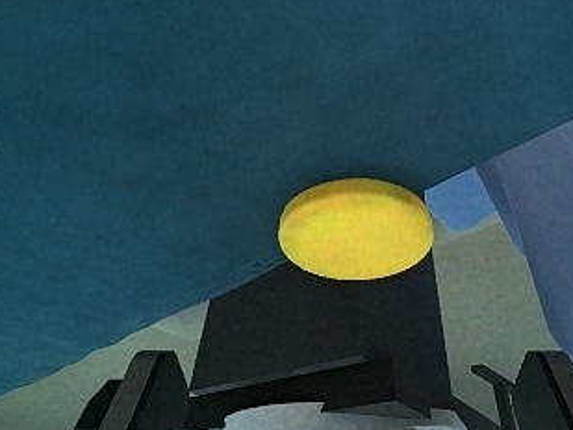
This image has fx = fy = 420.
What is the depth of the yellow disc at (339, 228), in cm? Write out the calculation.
True span ≈ 4.6 cm
Opposite edges: (280, 228), (433, 228)
Span in pixels = 433 - 280 = 153 px
Distance from the camera = focal length · true span / span in pixels = 420 · 4.6 / 153 = 12.6 cm
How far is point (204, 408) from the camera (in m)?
0.291
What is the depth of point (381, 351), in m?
0.258
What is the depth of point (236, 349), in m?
0.292
